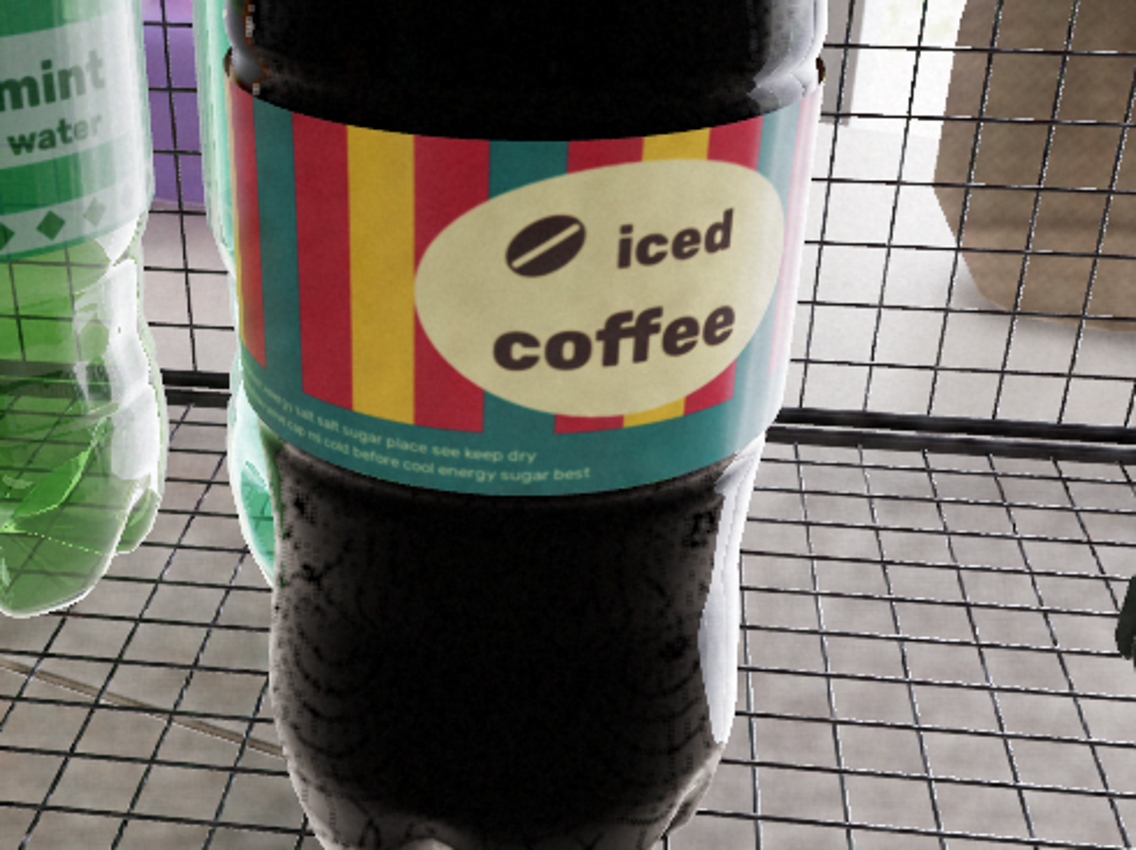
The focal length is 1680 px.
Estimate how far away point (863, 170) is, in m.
0.542
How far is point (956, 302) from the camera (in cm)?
43.8
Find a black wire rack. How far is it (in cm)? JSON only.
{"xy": [1067, 431], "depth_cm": 33.6}
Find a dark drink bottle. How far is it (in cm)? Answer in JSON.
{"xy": [562, 621], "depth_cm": 18.5}
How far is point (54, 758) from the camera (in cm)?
26.2
